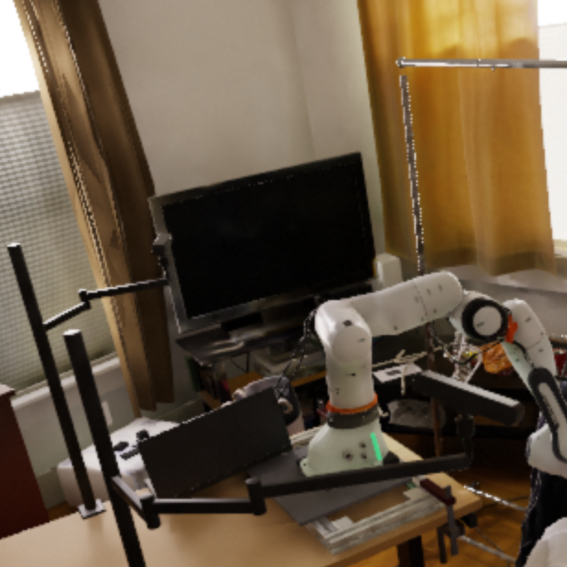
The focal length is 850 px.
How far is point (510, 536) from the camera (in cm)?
305.6
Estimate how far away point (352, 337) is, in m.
1.896
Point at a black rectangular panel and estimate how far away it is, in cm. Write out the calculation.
Position in the image: (201, 439)
Endpoints: (149, 474), (283, 419)
Span in pixels = sqrt((283 - 149)^2 + (474 - 419)^2) = 145 px
Physical span ≈ 35.5 cm
Depth = focal length * physical span / span in pixels = 850 * 35.5 / 145 = 208.1 cm
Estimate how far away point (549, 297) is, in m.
3.768
